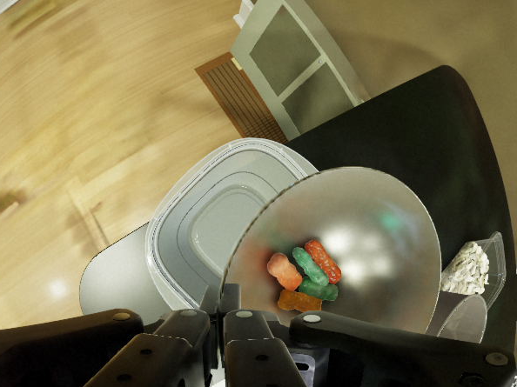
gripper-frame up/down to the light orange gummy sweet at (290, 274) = Up by 0.5 centimetres.
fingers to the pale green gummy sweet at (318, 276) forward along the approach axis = 4.1 centimetres.
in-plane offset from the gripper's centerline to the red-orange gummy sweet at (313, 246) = Right by 5.2 centimetres, up by 2.1 centimetres.
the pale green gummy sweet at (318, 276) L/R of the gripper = Right.
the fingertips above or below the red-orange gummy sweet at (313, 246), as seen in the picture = Below.
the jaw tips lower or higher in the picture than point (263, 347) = Higher.
